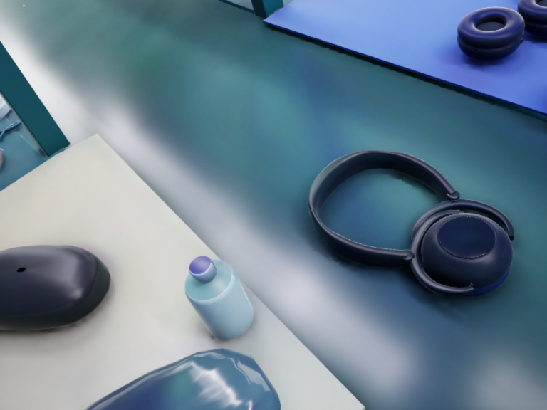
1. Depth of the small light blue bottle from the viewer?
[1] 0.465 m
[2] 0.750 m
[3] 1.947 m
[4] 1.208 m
[1] 0.465 m
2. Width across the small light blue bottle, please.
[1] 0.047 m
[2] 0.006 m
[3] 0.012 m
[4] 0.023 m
[1] 0.047 m
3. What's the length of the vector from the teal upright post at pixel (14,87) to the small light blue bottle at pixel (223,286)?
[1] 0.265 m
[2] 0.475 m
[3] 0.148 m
[2] 0.475 m
